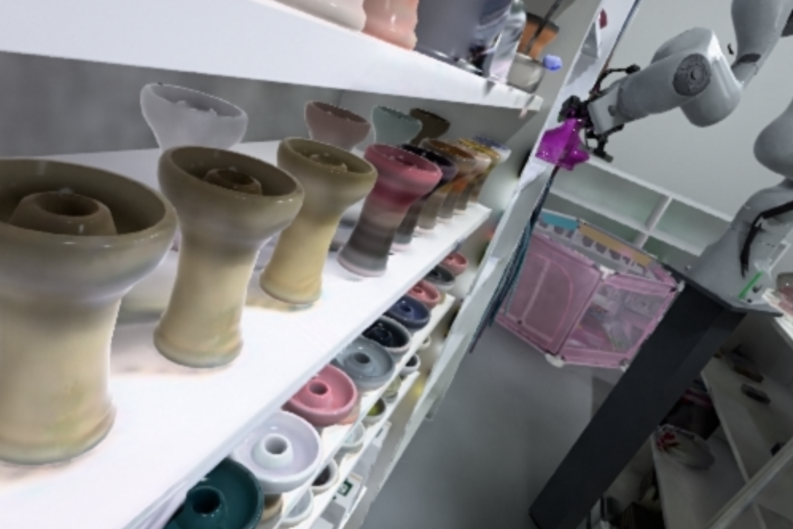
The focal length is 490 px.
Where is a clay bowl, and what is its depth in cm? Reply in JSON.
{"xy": [46, 242], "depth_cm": 12.2}
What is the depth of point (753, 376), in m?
1.535
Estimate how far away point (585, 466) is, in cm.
149.2
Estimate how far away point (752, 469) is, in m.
1.069
